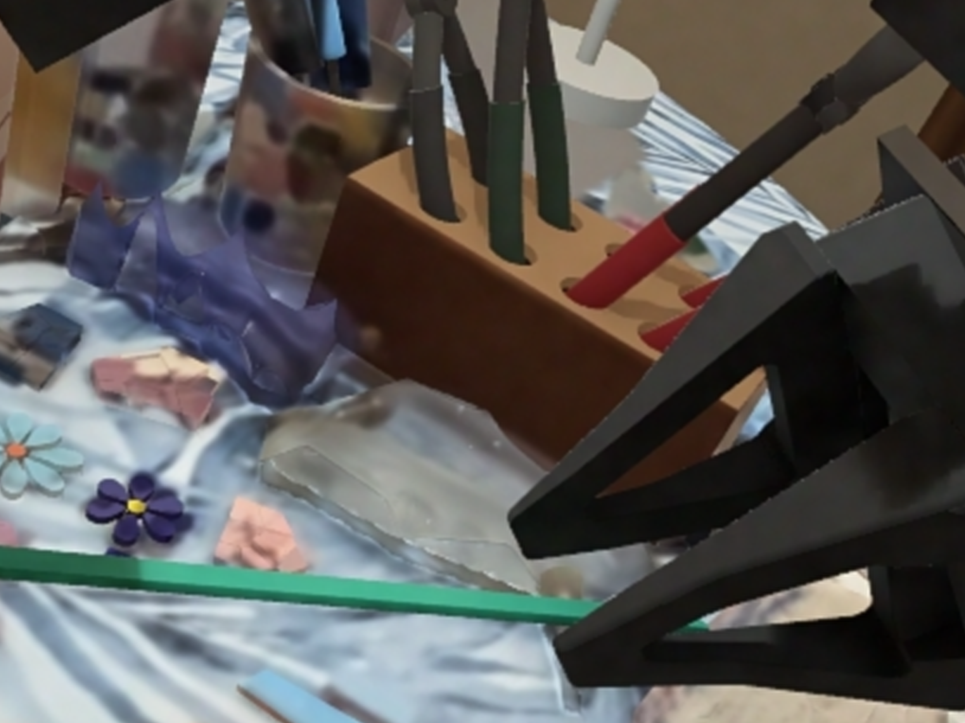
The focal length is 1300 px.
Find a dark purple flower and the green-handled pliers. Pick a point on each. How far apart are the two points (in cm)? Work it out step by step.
Dark purple flower: pixel (162, 525), depth ≈ 44.9 cm
Green-handled pliers: pixel (522, 20), depth ≈ 48.4 cm
Difference across the image ≈ 22.8 cm
Depth difference = 48.4 − 44.9 = 3.5 cm
Distance = √(difference across the image² + depth difference²) = √(22.8² + 3.5²) = 23.1 cm
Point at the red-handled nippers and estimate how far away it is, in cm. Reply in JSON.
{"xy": [724, 183], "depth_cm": 46.3}
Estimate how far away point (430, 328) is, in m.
0.534
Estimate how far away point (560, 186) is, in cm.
53.8
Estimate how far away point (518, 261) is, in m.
0.514
